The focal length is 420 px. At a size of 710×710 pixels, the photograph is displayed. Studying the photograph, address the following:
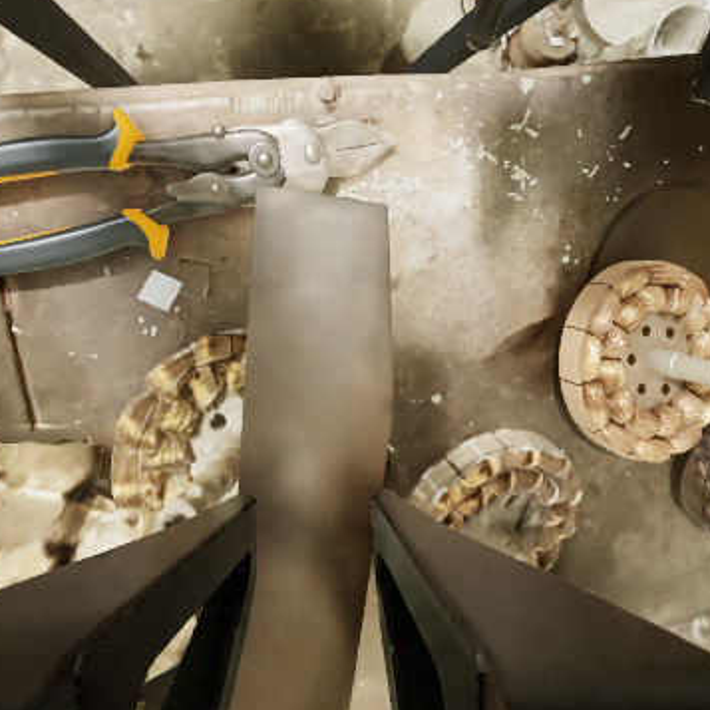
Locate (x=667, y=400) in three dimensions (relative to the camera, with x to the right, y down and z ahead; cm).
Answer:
(22.3, 1.9, 33.0)

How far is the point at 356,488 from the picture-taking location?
4.03 inches

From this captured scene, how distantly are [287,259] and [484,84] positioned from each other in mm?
247

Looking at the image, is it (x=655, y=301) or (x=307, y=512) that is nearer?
(x=307, y=512)

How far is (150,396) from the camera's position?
0.25 meters

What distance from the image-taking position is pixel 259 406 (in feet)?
0.32

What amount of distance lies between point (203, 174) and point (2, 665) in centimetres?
23.0

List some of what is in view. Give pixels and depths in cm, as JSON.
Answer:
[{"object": "copper wound stator", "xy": [649, 343], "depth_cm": 31.3}]

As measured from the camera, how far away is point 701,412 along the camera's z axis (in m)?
0.33

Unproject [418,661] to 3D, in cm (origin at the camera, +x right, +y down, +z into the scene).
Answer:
(1.0, 4.8, 8.8)

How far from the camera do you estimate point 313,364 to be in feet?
0.32

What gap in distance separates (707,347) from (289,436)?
1.150 feet

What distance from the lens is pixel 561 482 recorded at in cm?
33.7

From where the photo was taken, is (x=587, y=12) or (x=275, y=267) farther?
(x=587, y=12)

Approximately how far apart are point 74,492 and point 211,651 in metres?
0.23

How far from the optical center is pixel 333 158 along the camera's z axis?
9.09 inches

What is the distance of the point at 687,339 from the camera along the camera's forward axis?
0.33 meters

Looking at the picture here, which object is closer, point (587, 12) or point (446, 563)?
point (446, 563)
